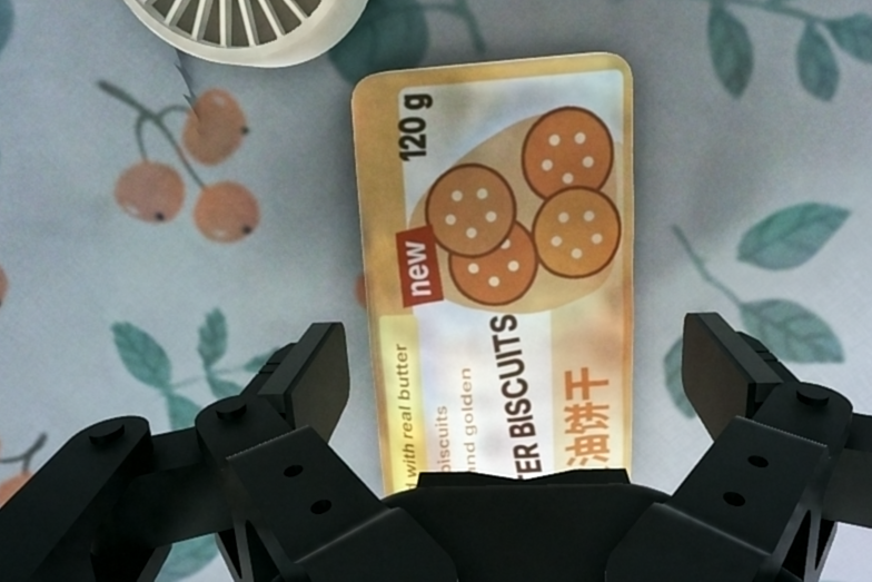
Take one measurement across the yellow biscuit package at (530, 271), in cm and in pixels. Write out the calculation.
Physical size ≈ 7.6 cm
Opposite edges: (365, 283), (632, 264)
Apparent size = √((632 − 365)² + (283 − 264)²) = 268 px
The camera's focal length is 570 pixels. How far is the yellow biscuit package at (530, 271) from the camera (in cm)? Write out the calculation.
Depth = focal length × physical size / apparent size = 570 × 7.6 / 268 = 16.2 cm
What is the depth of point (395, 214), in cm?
15.6
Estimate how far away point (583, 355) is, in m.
0.165
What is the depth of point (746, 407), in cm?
10.7
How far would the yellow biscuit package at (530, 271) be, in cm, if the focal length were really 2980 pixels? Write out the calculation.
Depth = focal length × physical size / apparent size = 2980 × 7.6 / 268 = 84.5 cm
